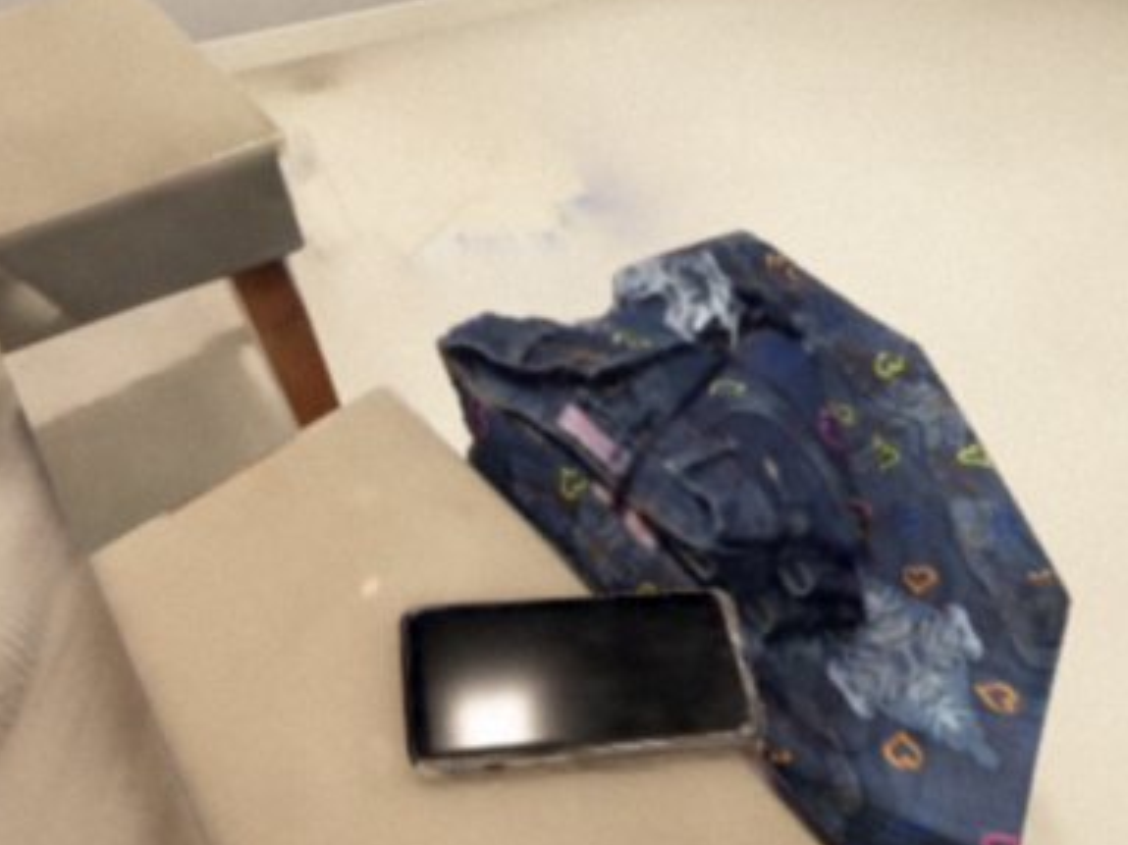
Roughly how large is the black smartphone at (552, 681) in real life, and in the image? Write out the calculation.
Physical span ≈ 15.5 cm
Opposite edges: (403, 692), (750, 667)
Apparent span = sqrt((750 - 403)^2 + (692 - 667)^2) = 348 px
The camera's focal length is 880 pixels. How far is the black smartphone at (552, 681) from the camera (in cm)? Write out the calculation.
Depth = focal length * physical span / apparent span = 880 * 15.5 / 348 = 39.2 cm
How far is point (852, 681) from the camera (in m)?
0.646
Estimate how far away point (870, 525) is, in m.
0.692
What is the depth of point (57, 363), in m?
1.314
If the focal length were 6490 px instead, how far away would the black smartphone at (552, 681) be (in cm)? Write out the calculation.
Depth = focal length * physical span / apparent span = 6490 * 15.5 / 348 = 289.1 cm
